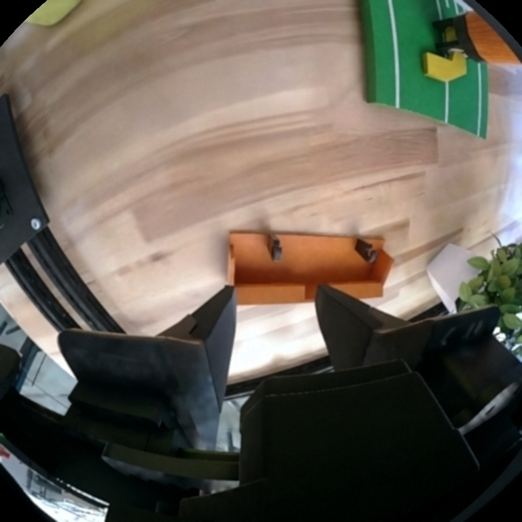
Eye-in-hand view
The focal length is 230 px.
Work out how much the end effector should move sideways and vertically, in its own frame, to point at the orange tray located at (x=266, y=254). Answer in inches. To line the gripper up with the orange tray located at (x=266, y=254) in its own frame, it should move 0.1 in left and 0.4 in down.
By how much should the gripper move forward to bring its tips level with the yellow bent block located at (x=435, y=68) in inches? Still 1.9 in.
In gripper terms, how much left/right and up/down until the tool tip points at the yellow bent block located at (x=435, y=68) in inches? Translate 5.2 in right and 6.4 in up.
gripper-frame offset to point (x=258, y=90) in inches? About 0.3 in left, 4.6 in up and 2.6 in forward.
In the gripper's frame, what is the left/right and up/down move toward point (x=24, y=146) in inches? Translate 8.1 in left and 4.2 in up.
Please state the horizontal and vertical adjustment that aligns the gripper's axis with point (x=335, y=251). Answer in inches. To center point (x=335, y=251) on the tool axis, the gripper moves 2.5 in right and 0.4 in down.
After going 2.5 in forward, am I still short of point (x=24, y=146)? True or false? false
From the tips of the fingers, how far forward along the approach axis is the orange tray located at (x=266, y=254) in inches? 3.4 in more.
